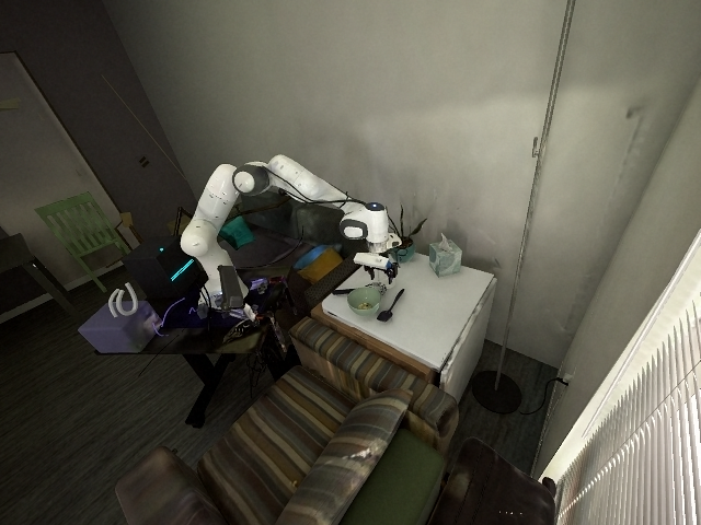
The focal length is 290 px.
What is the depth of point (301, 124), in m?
1.914
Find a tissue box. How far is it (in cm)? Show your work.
Position in the image: (443, 267)
Endpoints: (429, 261), (460, 255)
Span in the image = √((460 − 429)² + (261 − 255)²) = 32 px
Actual span ≈ 15.5 cm
Distance = focal length × actual span / span in the image = 290 × 15.5 / 32 = 140.5 cm
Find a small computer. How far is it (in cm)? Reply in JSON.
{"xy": [160, 261], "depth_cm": 133.9}
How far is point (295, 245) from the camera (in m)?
2.314
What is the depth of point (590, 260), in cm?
125.4
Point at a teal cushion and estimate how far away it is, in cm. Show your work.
Position in the image: (238, 235)
Endpoints: (225, 241), (248, 227)
Span in the image = √((248 − 225)² + (241 − 227)²) = 27 px
Actual span ≈ 22.1 cm
Distance = focal length × actual span / span in the image = 290 × 22.1 / 27 = 237.4 cm
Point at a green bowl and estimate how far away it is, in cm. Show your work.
Position in the image: (366, 294)
Endpoints: (347, 301), (380, 301)
Span in the image = 380 − 347 = 33 px
Actual span ≈ 14.9 cm
Distance = focal length × actual span / span in the image = 290 × 14.9 / 33 = 130.9 cm
